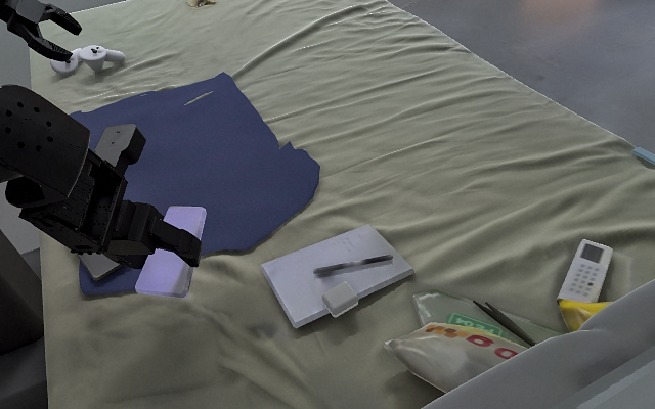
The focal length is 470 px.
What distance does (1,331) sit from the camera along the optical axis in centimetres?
95.3

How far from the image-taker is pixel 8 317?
3.082 ft

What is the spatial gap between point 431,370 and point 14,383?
0.848 meters

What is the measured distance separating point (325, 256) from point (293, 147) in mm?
330

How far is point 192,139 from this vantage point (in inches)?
43.54

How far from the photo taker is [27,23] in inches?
39.38

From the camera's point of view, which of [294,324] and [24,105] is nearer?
[24,105]

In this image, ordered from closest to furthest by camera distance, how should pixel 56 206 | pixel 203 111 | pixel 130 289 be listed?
pixel 56 206, pixel 130 289, pixel 203 111

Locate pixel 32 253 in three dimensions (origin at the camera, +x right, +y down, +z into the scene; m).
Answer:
(-0.758, 0.125, 1.199)

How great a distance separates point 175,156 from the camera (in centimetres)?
106.1

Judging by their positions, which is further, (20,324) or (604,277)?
(20,324)

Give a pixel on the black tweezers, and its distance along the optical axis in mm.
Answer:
(519,332), 680 mm

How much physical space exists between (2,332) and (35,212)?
0.663 meters

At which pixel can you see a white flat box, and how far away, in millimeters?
[358, 244], 828 millimeters

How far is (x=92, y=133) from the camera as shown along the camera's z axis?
115.0cm

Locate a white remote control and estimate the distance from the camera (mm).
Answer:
(595,271), 748 mm

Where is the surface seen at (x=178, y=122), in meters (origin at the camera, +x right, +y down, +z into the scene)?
(-0.371, -0.205, 1.164)

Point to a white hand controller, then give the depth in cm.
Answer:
[95,52], 134.2 cm

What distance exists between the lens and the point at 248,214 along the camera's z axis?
3.001ft

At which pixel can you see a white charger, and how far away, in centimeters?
[334, 303], 71.6 centimeters

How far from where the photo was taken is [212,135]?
111.3cm

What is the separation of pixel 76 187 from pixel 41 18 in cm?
78.6
